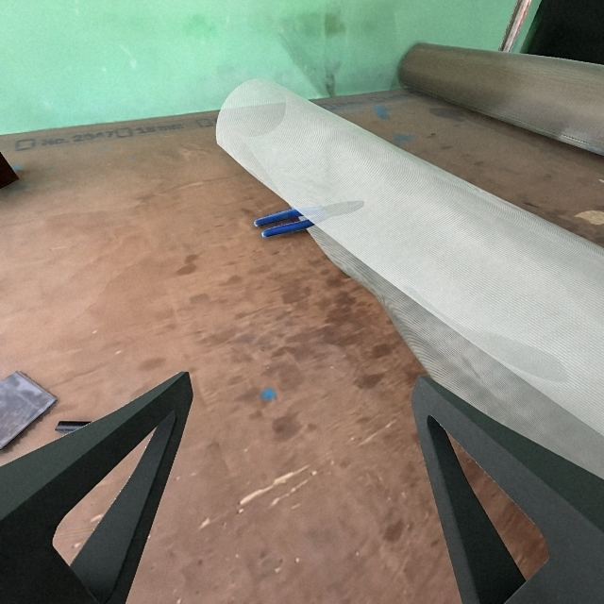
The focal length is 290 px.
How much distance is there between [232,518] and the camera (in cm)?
24.1

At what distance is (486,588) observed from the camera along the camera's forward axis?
74 mm

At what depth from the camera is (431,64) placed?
3.328ft

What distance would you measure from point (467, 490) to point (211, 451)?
9.70 inches

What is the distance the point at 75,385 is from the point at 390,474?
1.114ft

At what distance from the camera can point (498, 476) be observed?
0.066m

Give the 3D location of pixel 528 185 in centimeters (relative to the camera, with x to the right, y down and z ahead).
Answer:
(51.6, -26.6, 65.3)

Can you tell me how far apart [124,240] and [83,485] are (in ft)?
1.661

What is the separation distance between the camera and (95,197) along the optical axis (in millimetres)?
556

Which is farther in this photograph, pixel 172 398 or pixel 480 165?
pixel 480 165

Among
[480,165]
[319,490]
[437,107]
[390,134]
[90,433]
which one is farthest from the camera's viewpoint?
[437,107]

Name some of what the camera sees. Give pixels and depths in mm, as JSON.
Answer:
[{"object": "blue handled pliers", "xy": [272, 232], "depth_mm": 480}]

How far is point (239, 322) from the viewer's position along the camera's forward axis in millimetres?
375

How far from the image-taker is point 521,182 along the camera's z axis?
0.661 metres

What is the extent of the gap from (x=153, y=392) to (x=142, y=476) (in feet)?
0.088

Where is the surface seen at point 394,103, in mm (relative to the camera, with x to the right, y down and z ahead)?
(334, -722, 1037)

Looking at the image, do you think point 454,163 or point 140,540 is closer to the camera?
point 140,540

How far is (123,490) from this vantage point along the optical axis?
8.9cm
